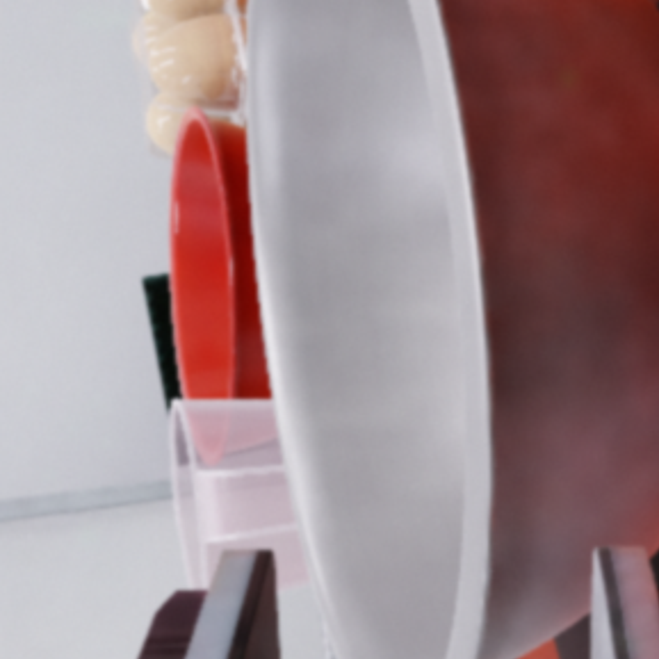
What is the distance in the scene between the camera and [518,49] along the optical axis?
240mm

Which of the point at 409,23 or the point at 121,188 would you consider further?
the point at 121,188

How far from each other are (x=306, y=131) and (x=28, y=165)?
1.239m

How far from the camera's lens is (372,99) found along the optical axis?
380mm

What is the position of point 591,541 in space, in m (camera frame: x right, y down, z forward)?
(0.046, 0.037, 0.255)

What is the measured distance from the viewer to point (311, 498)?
0.382m

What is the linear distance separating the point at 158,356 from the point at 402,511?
1196 mm

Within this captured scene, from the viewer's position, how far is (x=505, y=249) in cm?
22.8

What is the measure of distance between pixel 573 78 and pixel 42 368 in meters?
1.346

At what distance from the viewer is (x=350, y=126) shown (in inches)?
15.17

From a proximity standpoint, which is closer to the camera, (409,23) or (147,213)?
(409,23)

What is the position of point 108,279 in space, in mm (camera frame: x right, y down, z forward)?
(-232, -52, 1574)

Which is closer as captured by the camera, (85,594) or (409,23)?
(409,23)

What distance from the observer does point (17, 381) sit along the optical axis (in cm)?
153.7

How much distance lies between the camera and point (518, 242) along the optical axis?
0.754ft

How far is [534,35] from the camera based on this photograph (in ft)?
0.798

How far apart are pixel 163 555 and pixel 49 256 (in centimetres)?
33.4
